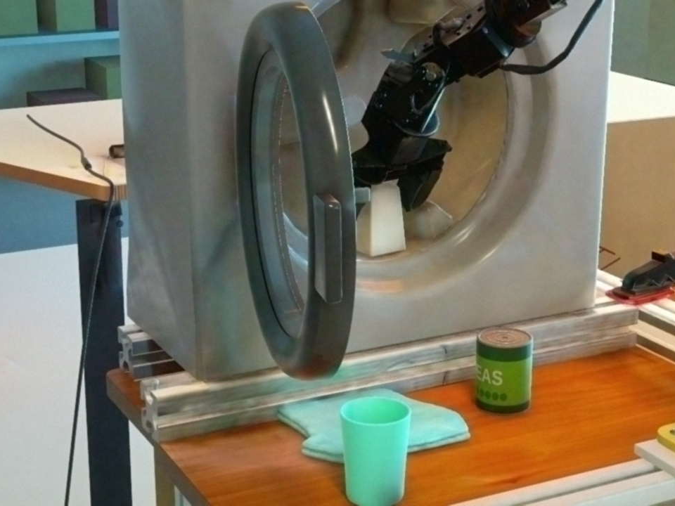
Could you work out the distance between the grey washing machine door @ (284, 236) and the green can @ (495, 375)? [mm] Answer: 238
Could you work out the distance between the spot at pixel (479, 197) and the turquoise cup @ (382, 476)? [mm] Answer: 332
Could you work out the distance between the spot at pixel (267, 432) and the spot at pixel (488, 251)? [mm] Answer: 245
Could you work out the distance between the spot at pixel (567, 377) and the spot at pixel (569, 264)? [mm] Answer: 98
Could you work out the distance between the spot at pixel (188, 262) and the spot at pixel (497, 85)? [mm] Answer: 323
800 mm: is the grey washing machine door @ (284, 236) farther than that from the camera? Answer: Yep.
